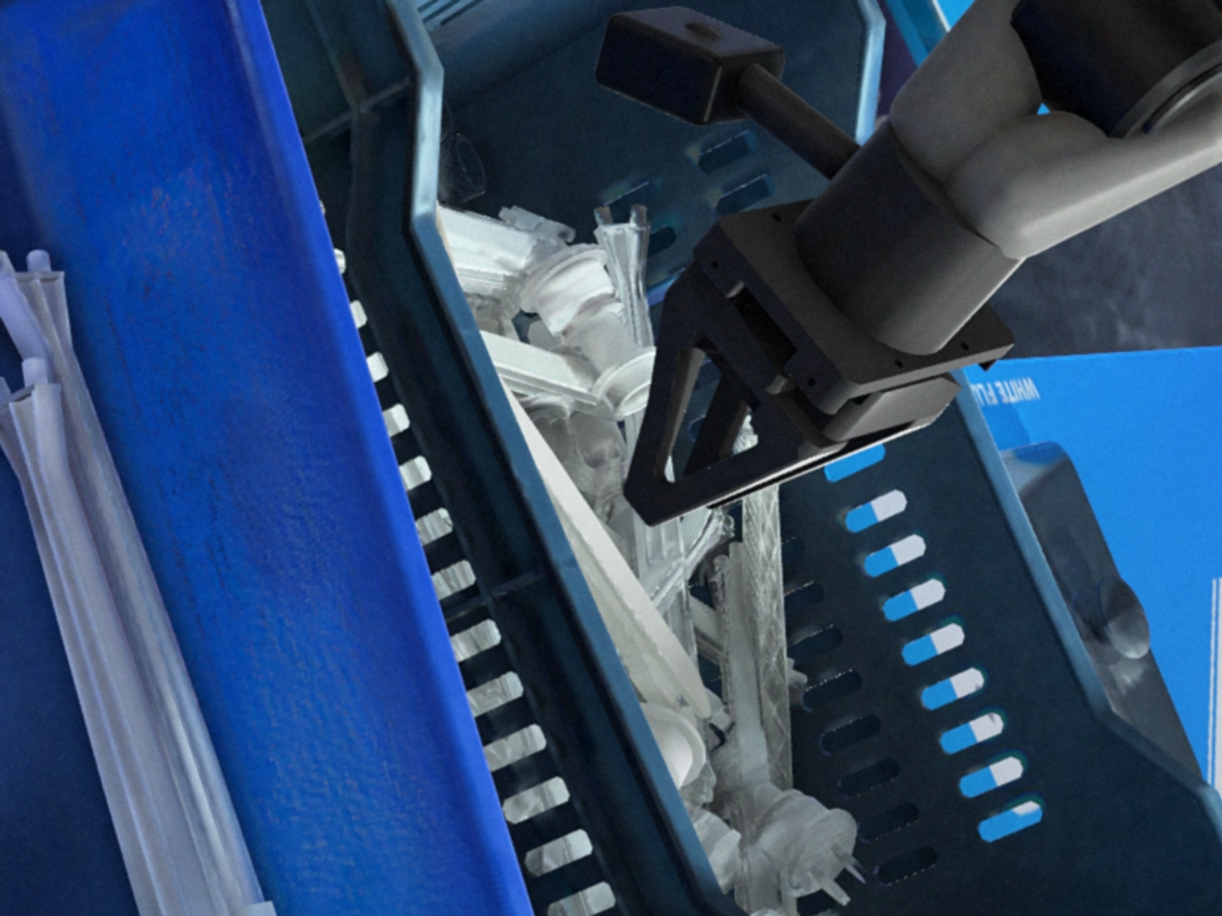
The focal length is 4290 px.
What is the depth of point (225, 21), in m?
1.203
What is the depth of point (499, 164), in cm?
175.6
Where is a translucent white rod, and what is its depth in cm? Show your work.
Pixel: (142, 797)
Edges: (80, 704), (142, 685)
Span in the image = sqrt((142 - 80)**2 + (704 - 685)**2) = 65 px
Actual span ~ 1.7 cm
Distance from the camera = focal length * actual span / span in the image = 4290 * 1.7 / 65 = 112.2 cm
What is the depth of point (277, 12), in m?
1.436
